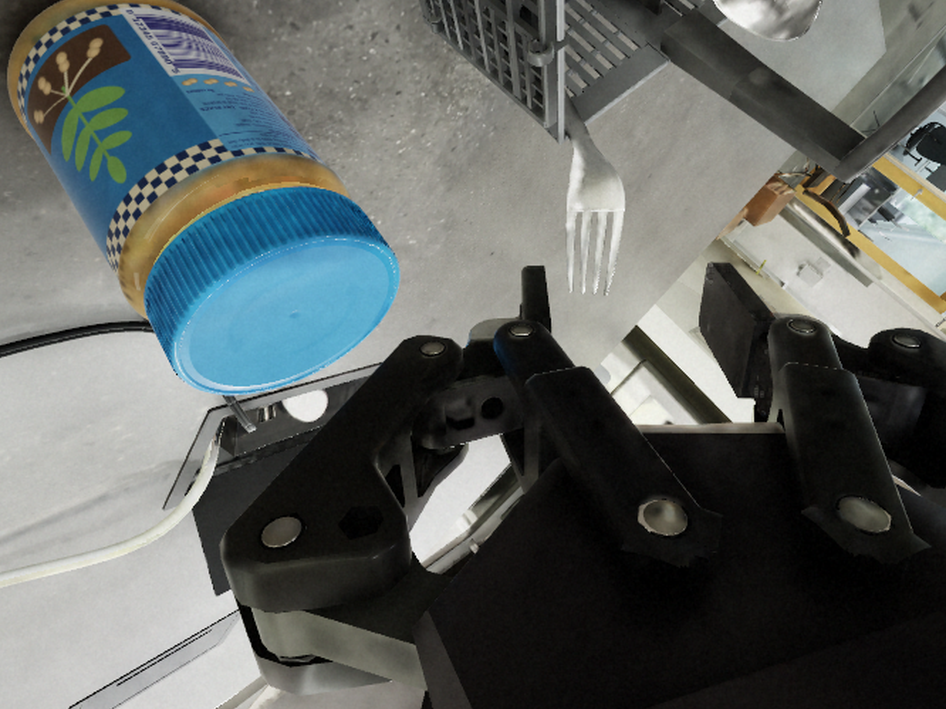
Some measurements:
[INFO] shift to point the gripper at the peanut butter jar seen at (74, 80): 16.5 cm left; 5.4 cm up
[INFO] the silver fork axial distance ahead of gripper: 7.7 cm
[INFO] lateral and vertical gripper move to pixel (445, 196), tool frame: 8.6 cm left; 5.0 cm down
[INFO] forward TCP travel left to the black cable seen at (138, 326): 12.2 cm
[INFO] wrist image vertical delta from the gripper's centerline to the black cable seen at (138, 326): 7.8 cm down
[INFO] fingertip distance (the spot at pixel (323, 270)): 8.9 cm
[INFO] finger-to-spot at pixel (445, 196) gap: 28.4 cm
